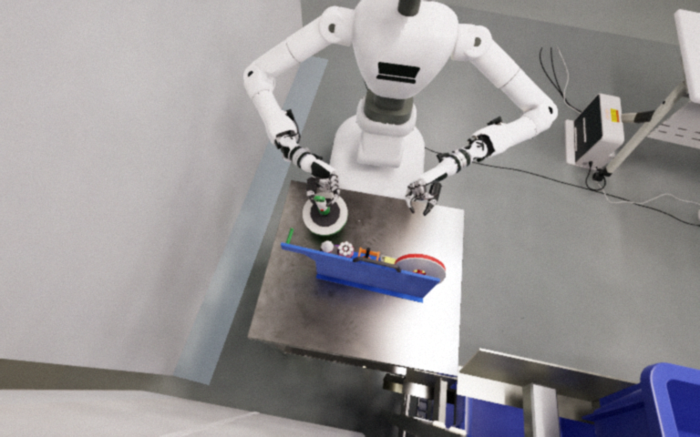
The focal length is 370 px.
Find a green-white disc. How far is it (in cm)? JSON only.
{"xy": [343, 211], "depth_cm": 114.4}
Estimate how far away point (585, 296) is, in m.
1.91
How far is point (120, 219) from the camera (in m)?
1.08
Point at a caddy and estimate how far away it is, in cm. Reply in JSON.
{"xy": [381, 278], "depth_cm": 102.2}
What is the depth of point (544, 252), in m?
2.01
